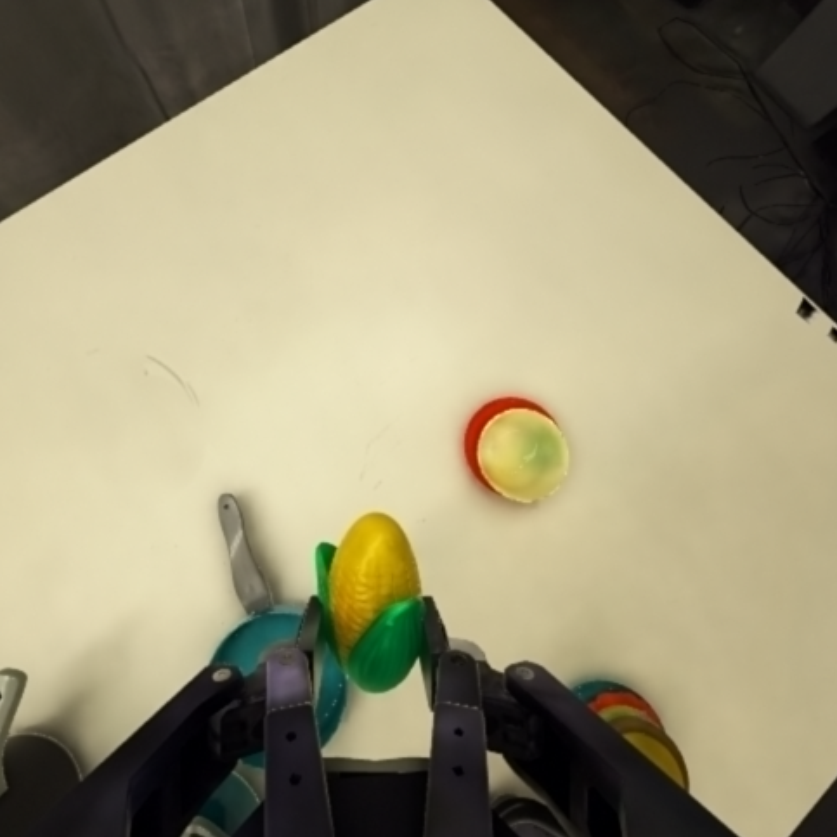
> which of the cream bowl near (506, 460) and the toy corn near (364, 572) does the camera see from farther away
Options: the cream bowl | the toy corn
the cream bowl
> What gripper opening do I need for the toy corn near (364, 572)?
Options: 0.167 metres | 0.064 metres | 0.040 metres | 0.104 metres
0.040 metres
> How much does the toy corn near (364, 572) measure along its longest side?
Options: 0.037 metres | 0.066 metres
0.066 metres
> Can you measure the toy corn near (364, 572) to the cream bowl near (506, 460)?
Options: 0.262 metres | 0.159 metres
0.262 metres
